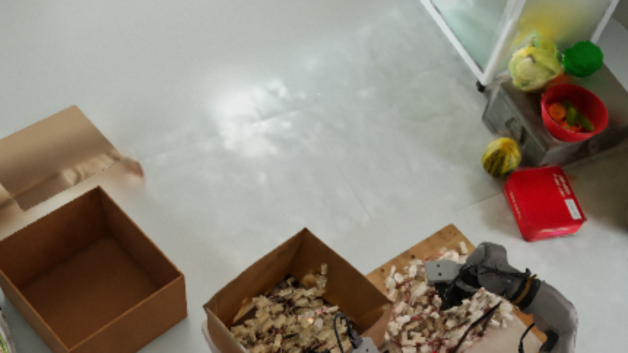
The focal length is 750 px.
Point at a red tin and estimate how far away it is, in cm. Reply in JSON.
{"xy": [530, 203], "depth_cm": 295.3}
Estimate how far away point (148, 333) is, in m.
2.42
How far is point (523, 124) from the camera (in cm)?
306.0
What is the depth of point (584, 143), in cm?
308.2
